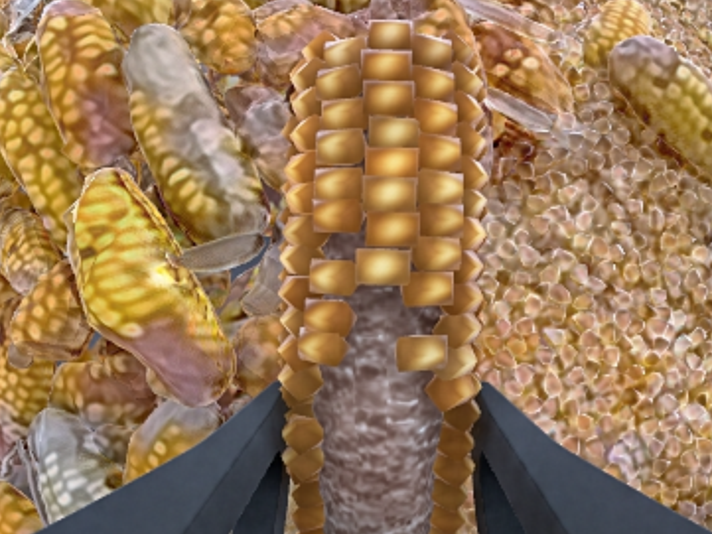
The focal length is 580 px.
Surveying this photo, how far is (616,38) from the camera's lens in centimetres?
22.0

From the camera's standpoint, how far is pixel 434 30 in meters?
0.182

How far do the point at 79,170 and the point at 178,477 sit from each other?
0.509ft

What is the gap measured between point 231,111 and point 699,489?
224 mm

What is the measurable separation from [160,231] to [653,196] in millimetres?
187

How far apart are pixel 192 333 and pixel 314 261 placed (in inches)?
3.30

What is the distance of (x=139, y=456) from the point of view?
0.591 ft

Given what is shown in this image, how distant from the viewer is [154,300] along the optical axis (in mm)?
163

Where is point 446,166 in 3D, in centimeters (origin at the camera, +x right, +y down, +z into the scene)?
(1.5, -1.6, 9.2)

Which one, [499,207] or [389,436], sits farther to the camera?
[499,207]

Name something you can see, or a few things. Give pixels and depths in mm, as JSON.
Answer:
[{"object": "partly shelled corn cob", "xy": [393, 219], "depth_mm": 89}]

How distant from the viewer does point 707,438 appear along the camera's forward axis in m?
0.192

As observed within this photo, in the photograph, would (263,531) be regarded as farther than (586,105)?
No

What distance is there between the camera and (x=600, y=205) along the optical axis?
0.216 m

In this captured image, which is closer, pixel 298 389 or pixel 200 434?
pixel 298 389

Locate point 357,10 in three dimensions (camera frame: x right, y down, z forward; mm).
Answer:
(0, -104, 221)

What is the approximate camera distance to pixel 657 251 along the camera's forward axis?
0.210m

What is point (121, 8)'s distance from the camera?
196 millimetres
